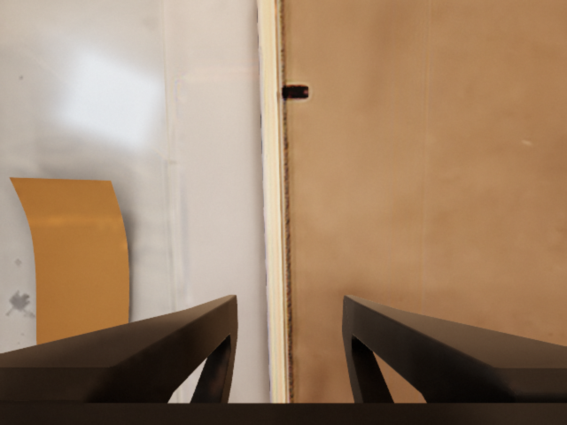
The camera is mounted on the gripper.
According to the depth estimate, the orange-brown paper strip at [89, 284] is 16.0 cm from the camera.
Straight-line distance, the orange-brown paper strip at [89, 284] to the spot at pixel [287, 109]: 12.4 cm.
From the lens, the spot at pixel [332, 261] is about 13.8 cm away.
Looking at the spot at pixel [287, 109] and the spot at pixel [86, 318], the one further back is the spot at pixel [86, 318].
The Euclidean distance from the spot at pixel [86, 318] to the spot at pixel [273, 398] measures 9.8 cm.
